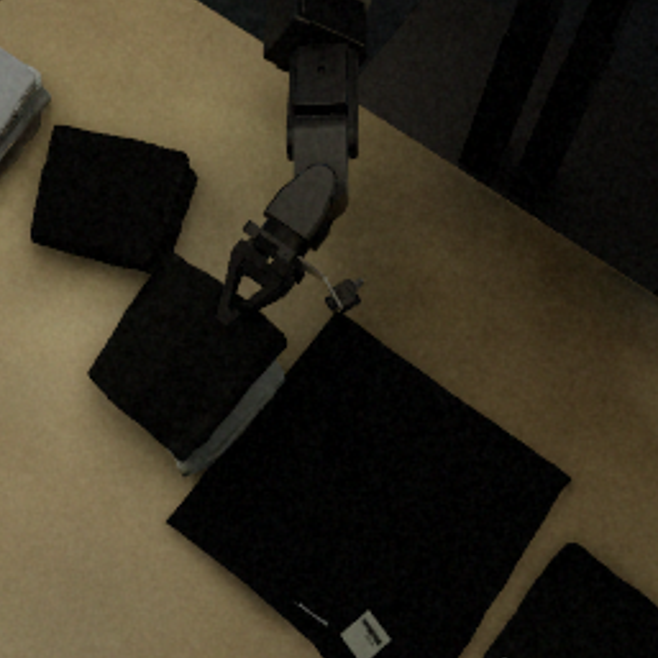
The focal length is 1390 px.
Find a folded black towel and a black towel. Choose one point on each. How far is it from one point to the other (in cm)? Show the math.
Folded black towel: pixel (193, 390), depth ≈ 146.2 cm
Black towel: pixel (405, 549), depth ≈ 143.9 cm
Difference across the image ≈ 27.3 cm
Depth difference = 146.2 - 143.9 = 2.3 cm
Total distance = √(difference across the image² + depth difference²) = √(27.3² + 2.3²) = 27.4 cm
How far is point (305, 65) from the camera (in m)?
1.586
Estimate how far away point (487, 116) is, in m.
2.188
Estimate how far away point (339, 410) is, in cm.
152.1
